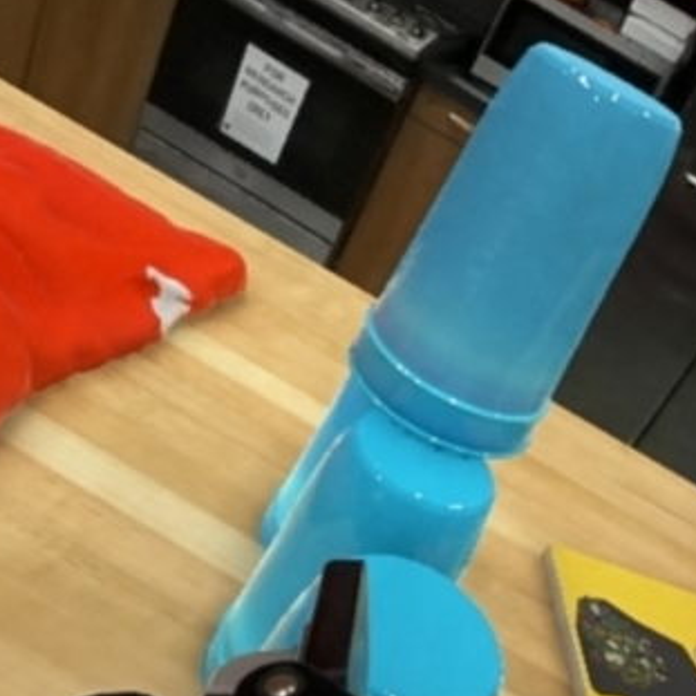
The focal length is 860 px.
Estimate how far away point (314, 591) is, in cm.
20.4
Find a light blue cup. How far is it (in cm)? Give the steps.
Pixel: (529, 164)
Opposite edges: (419, 436), (604, 71)
Span in the image = √((604 − 419)² + (436 − 71)²) = 409 px
True span ≈ 12.1 cm
Depth = focal length × true span / span in the image = 860 × 12.1 / 409 = 25.4 cm
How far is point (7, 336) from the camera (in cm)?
36.4
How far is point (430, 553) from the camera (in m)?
0.26
